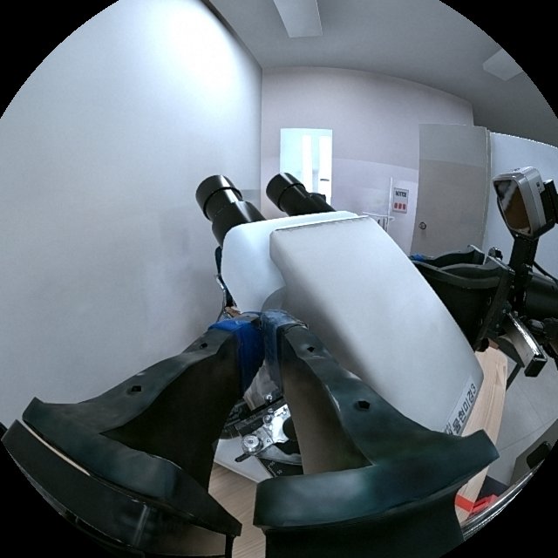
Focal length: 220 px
Q: How far away does point (x=200, y=157) sit from the point where this was shot in centimeters? Leave out the unit.
A: 122
Q: Tell me how far into the scene point (x=71, y=297) sits, measured from the camera. I need it in centimeters. Leave out the unit.
A: 54
Q: Less than 50 centimetres from the camera: is that where point (x=99, y=320) is?
A: No.
Q: Can you measure point (x=71, y=297) to point (x=141, y=444) in centimeters? Leave out the unit.
A: 89
